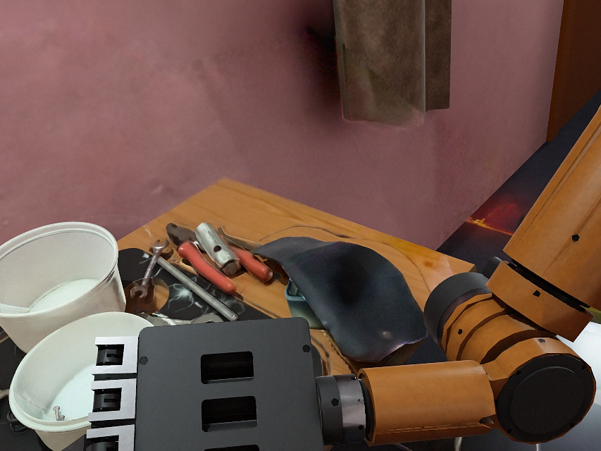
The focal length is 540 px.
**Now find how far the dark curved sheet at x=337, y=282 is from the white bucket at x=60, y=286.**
About 0.366 m, straight-line.

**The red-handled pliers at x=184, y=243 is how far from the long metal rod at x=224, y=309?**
They're about 0.159 m apart.

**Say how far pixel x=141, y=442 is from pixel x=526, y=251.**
0.301 m or so.

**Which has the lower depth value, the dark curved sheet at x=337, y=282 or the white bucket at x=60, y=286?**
That's the dark curved sheet.

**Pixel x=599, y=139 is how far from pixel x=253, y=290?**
~0.425 m

